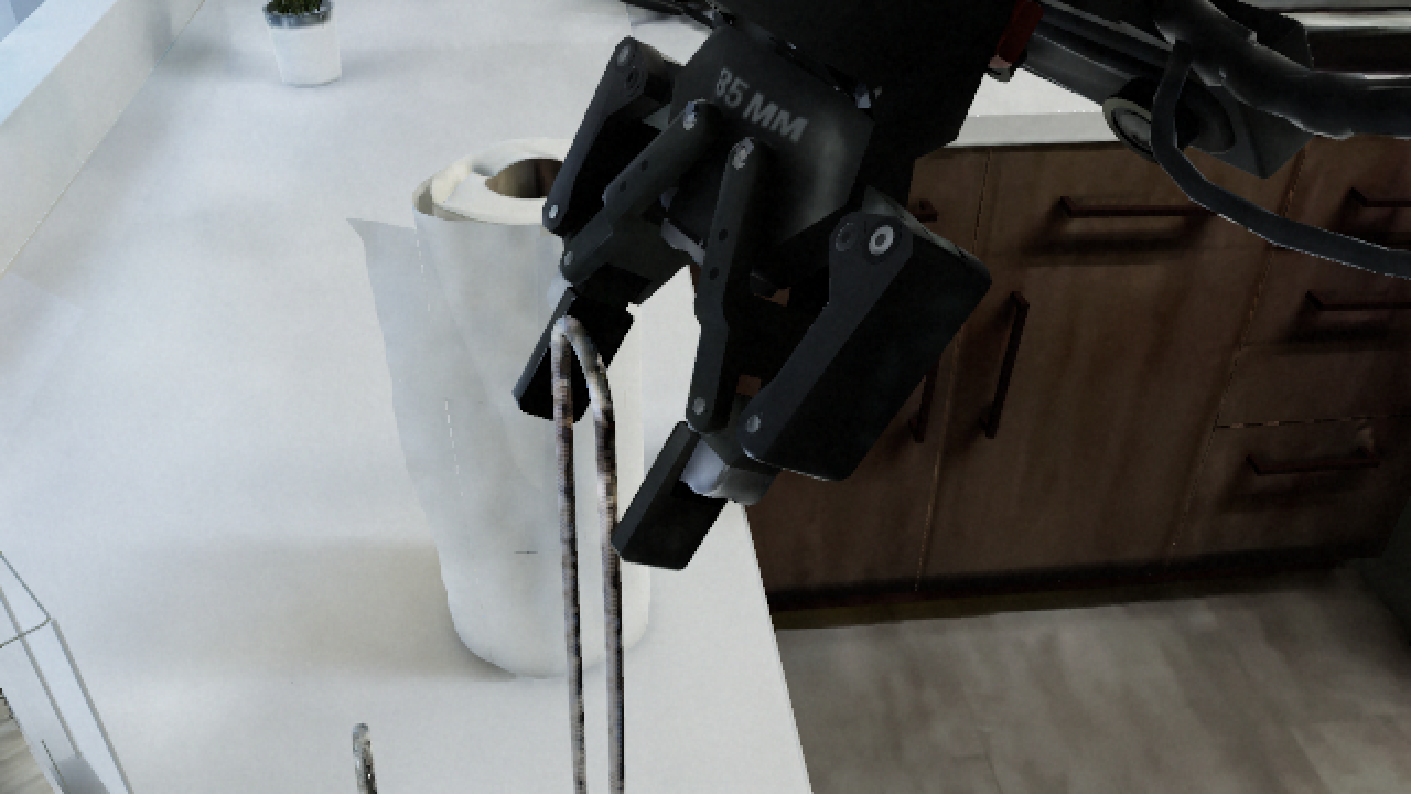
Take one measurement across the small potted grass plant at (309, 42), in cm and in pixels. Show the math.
Physical size ≈ 7.1 cm
Opposite edges: (273, 45), (336, 40)
Apparent size = sqrt((336 - 273)^2 + (45 - 40)^2) = 63 px
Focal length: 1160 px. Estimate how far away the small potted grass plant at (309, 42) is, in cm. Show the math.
Distance from the camera = focal length * physical size / apparent size = 1160 * 7.1 / 63 = 130.7 cm
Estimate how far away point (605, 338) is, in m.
0.328
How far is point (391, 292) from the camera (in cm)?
54.4
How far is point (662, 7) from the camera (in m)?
1.603
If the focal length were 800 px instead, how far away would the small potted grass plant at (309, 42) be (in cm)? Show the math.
Distance from the camera = focal length * physical size / apparent size = 800 * 7.1 / 63 = 90.2 cm
